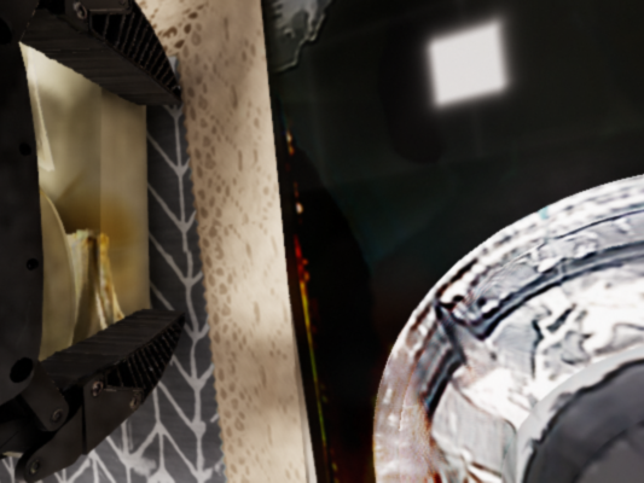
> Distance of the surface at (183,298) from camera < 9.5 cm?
No
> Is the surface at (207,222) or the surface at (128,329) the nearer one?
surface at (128,329)
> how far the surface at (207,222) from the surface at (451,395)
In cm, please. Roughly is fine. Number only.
14
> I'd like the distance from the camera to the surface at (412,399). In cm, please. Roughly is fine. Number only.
13
